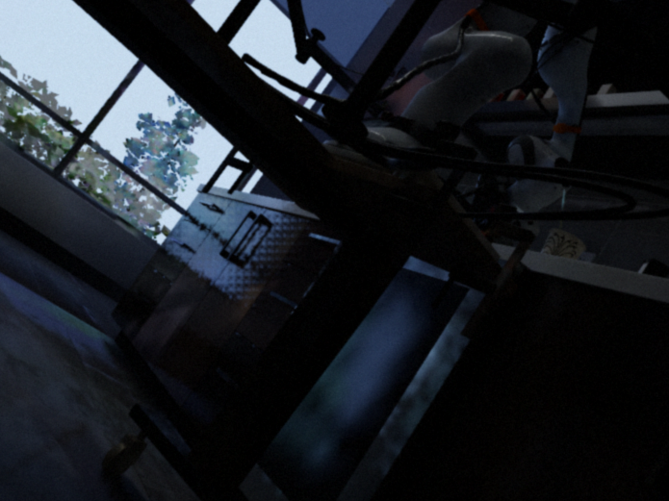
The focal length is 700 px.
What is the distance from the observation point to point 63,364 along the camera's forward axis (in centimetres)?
216.1

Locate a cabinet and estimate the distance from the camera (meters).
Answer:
(205, 265), 2.762 meters

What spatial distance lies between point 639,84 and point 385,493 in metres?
1.788

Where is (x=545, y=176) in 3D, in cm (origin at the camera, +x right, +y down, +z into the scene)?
(22.7, -8.0, 76.7)

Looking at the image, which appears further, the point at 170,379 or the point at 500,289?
the point at 170,379

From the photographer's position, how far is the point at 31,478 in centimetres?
119.5

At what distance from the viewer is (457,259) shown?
1.190m

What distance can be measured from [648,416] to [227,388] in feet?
4.143

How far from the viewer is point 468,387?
136.5 cm

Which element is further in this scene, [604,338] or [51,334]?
[51,334]

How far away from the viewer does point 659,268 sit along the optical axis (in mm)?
1826

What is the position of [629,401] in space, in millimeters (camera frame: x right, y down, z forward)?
(450, 231, 1094)

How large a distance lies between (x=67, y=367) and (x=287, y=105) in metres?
1.452

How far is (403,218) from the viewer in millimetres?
1168

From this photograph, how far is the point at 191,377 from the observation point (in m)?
2.264

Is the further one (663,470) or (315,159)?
(315,159)

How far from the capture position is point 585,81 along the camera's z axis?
5.379 ft

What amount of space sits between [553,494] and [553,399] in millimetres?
165
